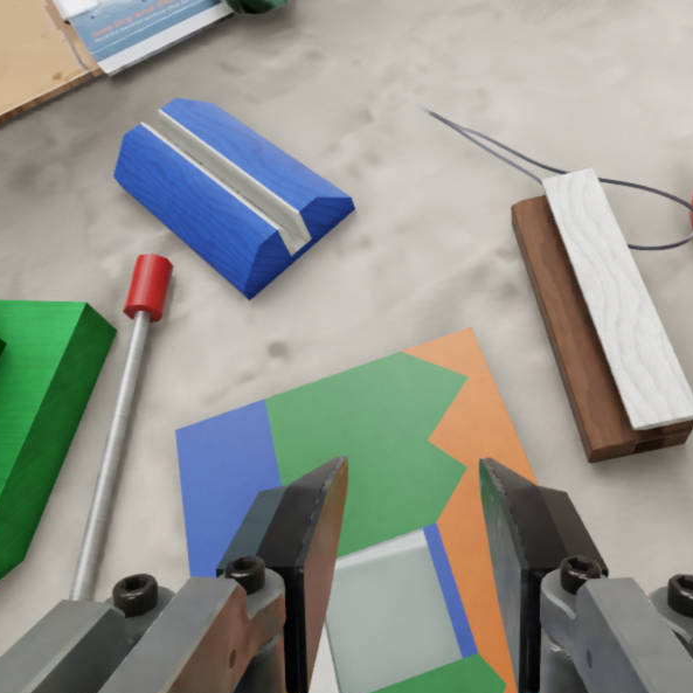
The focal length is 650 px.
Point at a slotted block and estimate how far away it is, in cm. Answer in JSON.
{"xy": [236, 173], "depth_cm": 29.1}
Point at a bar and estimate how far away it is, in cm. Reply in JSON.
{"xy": [577, 270], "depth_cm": 23.2}
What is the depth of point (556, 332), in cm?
23.3
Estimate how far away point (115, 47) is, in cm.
38.3
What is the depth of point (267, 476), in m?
0.23
